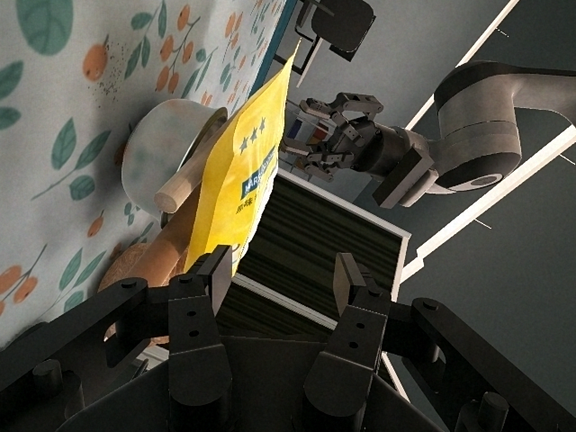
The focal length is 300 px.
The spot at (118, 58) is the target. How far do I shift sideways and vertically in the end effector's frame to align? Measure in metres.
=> left 0.112 and up 0.115
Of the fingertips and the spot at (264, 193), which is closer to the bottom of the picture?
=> The fingertips
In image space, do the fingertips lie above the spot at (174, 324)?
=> Yep
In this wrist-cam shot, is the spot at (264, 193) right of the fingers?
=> Nope
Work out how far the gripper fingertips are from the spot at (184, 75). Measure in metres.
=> 0.262
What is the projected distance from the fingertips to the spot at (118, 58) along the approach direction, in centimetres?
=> 7.4
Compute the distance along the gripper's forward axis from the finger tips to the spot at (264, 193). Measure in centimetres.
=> 14.8
